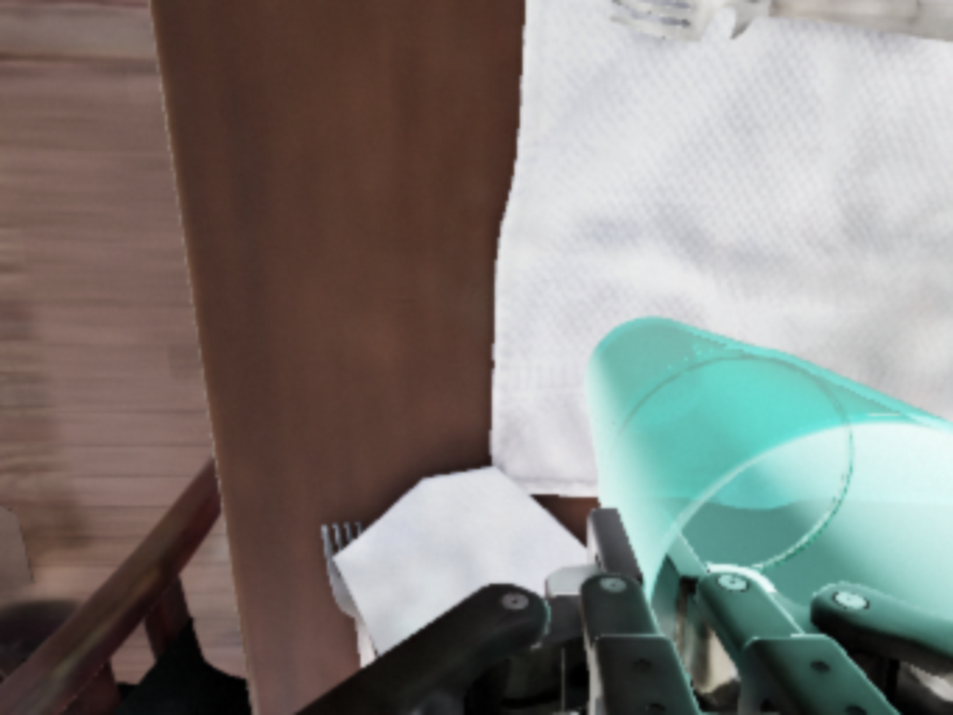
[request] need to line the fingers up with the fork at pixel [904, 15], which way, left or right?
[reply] right
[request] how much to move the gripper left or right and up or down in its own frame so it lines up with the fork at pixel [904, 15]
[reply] right by 140 millimeters; up by 166 millimeters
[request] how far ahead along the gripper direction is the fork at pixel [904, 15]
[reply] 161 millimeters
